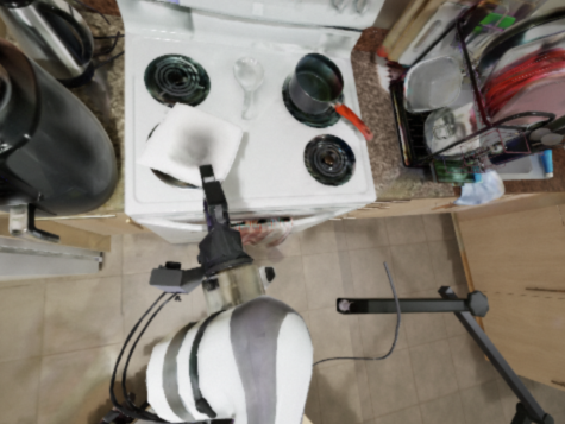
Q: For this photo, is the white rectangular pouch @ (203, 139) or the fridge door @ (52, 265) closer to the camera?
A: the white rectangular pouch
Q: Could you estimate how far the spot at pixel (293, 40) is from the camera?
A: 877 mm
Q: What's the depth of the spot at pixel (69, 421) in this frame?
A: 1213 mm
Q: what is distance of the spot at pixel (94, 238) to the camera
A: 1204 mm
